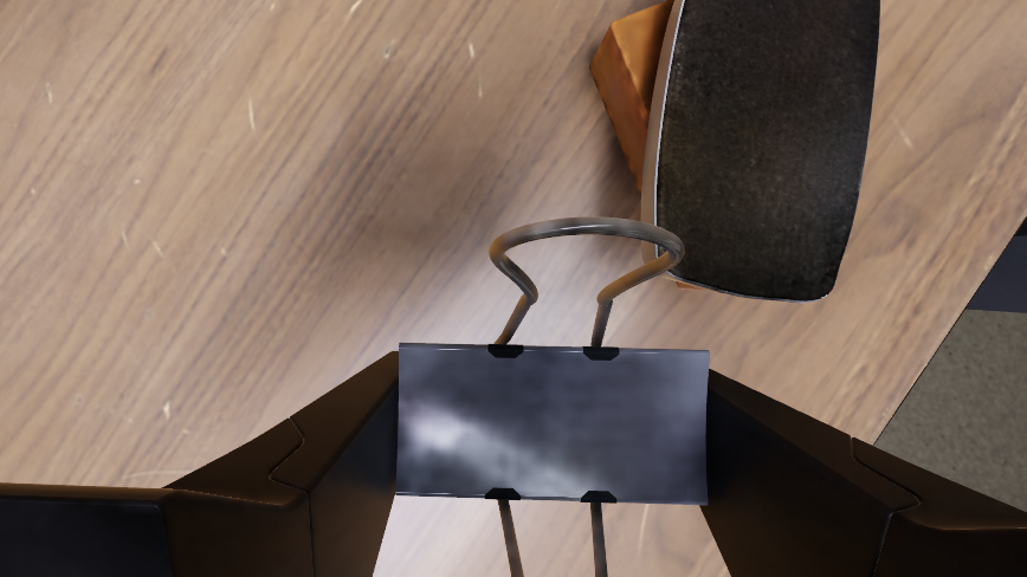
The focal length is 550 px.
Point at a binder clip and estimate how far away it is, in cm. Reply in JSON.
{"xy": [456, 442], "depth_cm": 9.0}
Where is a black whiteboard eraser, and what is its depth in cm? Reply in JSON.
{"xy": [748, 161], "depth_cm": 15.8}
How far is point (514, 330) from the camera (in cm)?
8.4
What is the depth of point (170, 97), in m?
0.234
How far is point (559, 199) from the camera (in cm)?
22.7
